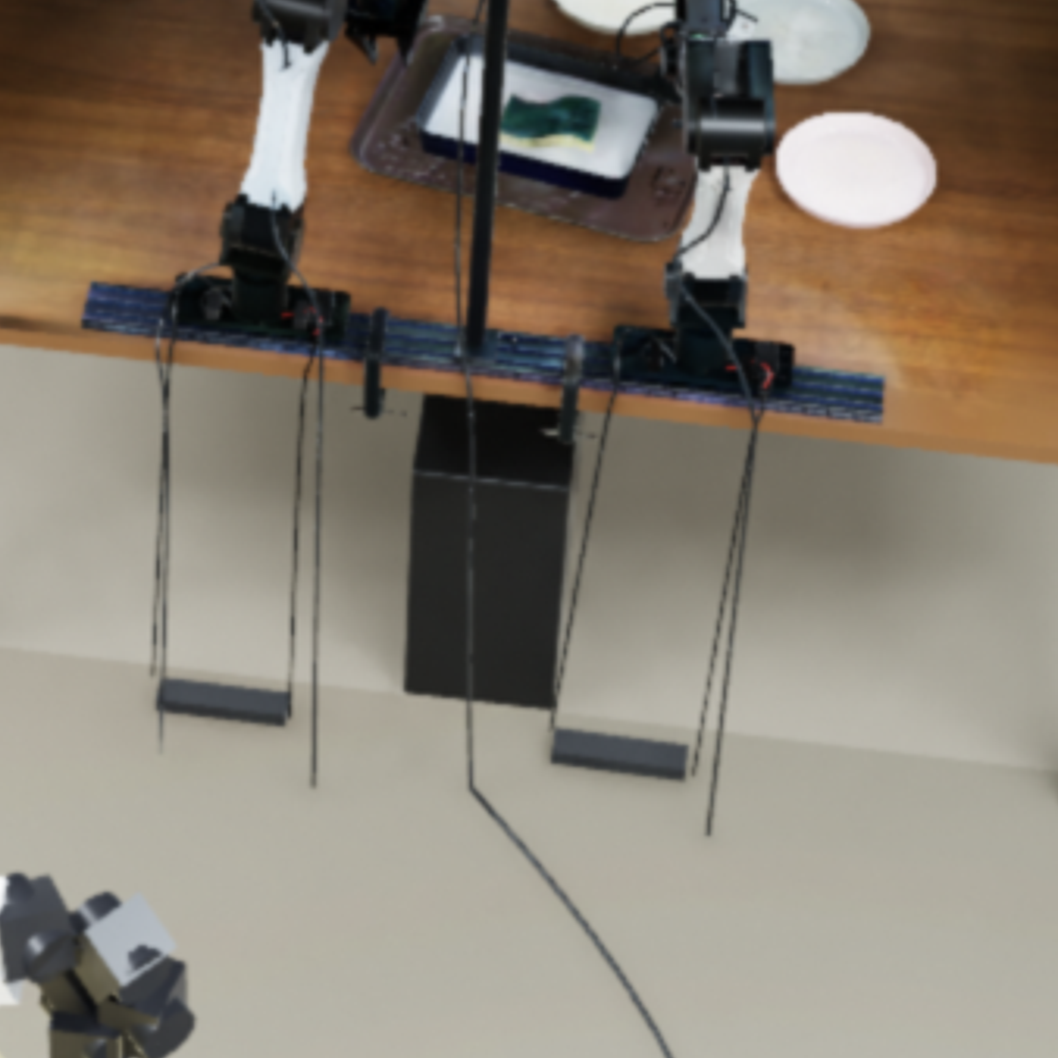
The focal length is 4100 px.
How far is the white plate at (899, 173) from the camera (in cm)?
474.9
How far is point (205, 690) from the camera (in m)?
5.181
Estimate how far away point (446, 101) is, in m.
4.914
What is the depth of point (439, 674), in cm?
516.5
